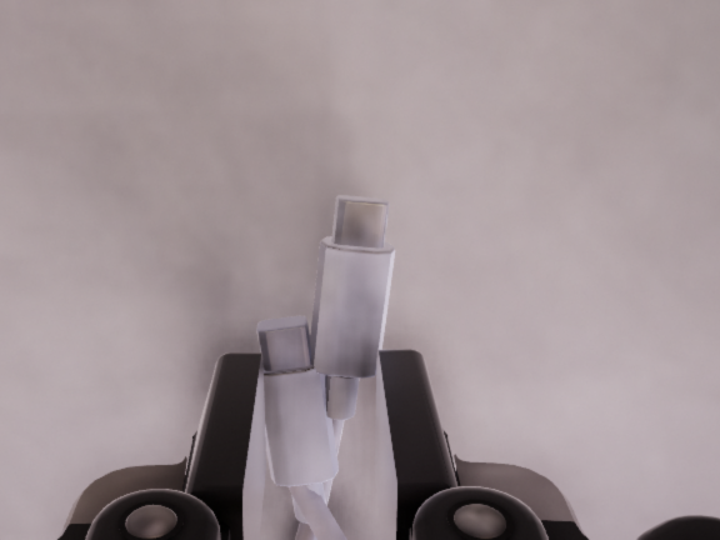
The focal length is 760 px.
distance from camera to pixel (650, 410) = 13.2 centimeters
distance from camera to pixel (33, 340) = 12.1 centimeters
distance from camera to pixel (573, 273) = 12.3 centimeters
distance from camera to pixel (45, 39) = 10.6 centimeters
